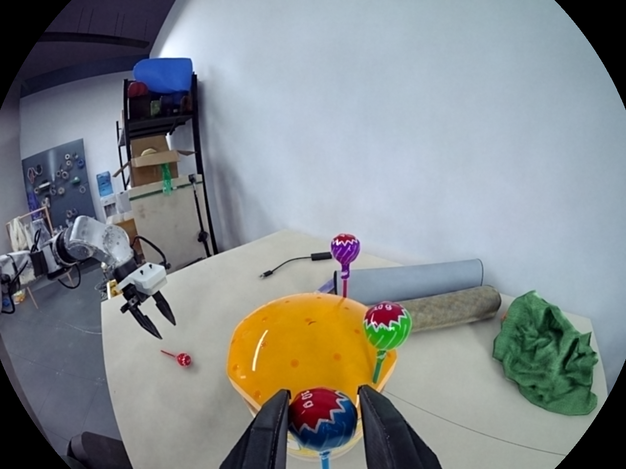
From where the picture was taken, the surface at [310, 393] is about 7.0cm away.
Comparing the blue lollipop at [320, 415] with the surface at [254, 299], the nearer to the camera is the blue lollipop at [320, 415].
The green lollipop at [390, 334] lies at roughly 10.3cm from the camera.
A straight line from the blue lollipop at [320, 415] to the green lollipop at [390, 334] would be 5.7cm long.
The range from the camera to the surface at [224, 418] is 25.8cm.
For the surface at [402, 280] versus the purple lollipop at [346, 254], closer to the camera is the purple lollipop at [346, 254].
